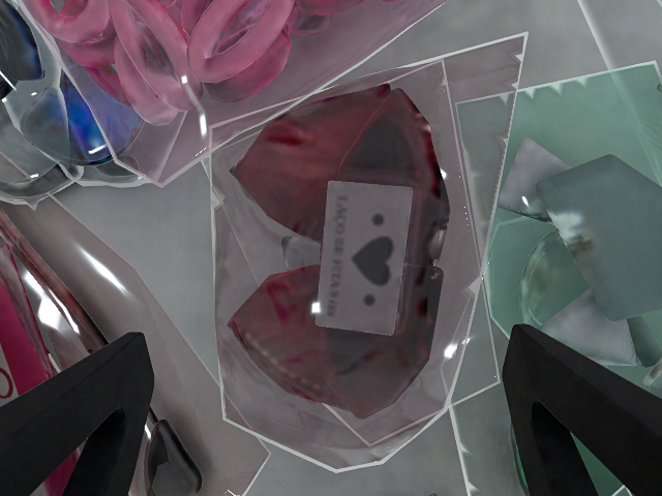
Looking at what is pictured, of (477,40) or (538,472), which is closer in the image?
(538,472)

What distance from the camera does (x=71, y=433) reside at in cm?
7.3

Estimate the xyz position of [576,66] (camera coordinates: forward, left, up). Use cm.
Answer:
(17.3, -8.5, 6.3)

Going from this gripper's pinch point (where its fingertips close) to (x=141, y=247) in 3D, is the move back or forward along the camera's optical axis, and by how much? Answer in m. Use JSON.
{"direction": "forward", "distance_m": 0.075}

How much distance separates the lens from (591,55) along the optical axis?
17.3cm

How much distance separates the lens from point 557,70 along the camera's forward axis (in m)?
0.17

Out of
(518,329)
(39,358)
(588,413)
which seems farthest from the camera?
(39,358)

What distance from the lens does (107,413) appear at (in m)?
0.08

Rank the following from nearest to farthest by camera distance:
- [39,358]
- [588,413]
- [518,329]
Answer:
[588,413] < [518,329] < [39,358]

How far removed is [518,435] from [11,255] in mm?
158

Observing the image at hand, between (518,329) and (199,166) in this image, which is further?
(199,166)

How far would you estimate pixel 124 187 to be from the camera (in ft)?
0.57

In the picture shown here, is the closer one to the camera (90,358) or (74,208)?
(90,358)

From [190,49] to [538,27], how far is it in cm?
12.2

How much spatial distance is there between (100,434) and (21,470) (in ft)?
0.09

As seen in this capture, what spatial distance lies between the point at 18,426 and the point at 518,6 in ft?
0.61

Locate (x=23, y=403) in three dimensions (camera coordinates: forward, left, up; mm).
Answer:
(69, 42, -21)

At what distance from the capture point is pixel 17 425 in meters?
0.06

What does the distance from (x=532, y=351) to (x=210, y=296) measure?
119 millimetres

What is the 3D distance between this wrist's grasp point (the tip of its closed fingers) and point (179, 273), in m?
0.09

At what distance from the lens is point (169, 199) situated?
0.18 meters

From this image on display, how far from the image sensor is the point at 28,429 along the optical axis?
0.208ft

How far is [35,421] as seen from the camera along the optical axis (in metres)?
0.07

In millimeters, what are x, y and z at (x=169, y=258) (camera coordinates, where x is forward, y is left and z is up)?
(177, 57, -4)

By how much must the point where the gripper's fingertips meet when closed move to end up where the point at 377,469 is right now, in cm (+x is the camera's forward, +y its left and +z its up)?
(7.9, -1.8, -5.9)

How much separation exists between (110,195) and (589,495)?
0.536 ft

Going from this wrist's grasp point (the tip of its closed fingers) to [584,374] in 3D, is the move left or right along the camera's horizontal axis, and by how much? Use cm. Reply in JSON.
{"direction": "right", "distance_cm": 3.8}
